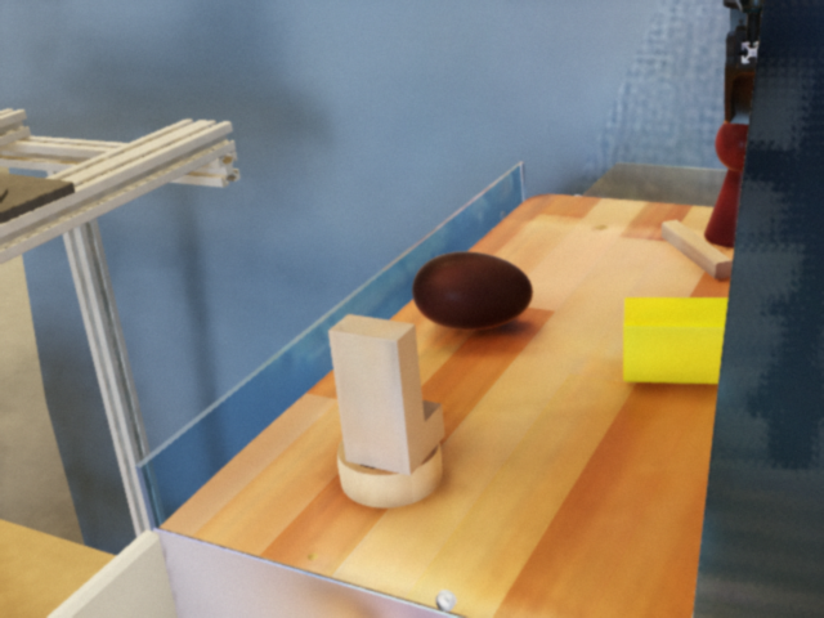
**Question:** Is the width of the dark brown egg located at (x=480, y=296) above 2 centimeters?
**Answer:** Yes

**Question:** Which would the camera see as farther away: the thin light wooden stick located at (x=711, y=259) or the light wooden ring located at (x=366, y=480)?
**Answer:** The thin light wooden stick, by depth.

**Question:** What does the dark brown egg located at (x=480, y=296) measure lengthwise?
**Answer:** 5.9 centimeters.

